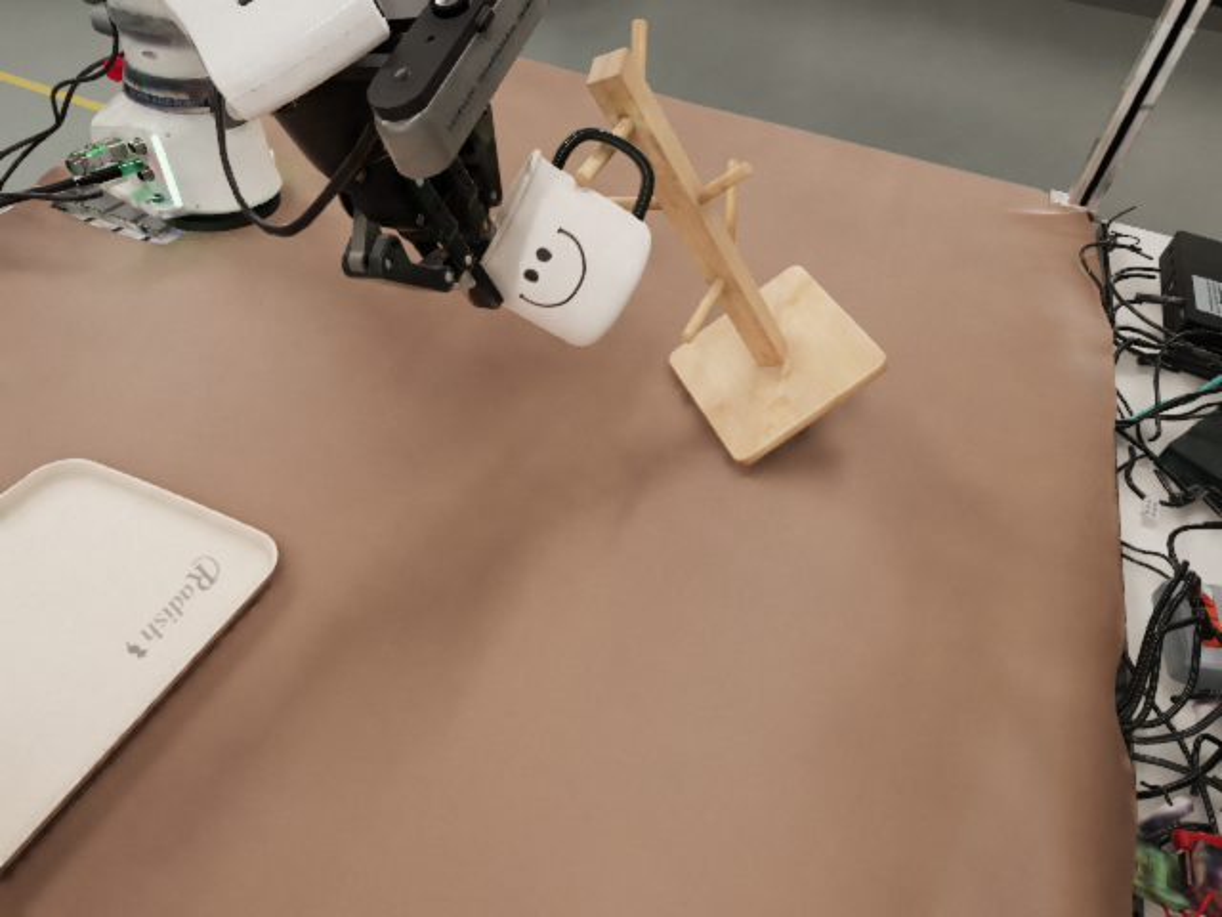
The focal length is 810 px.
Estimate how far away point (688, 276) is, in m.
0.954
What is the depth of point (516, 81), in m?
1.331
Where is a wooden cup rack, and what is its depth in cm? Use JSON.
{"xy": [781, 384], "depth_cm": 73.6}
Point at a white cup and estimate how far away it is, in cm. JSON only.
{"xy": [547, 276], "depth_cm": 47.4}
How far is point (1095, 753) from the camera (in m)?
0.562
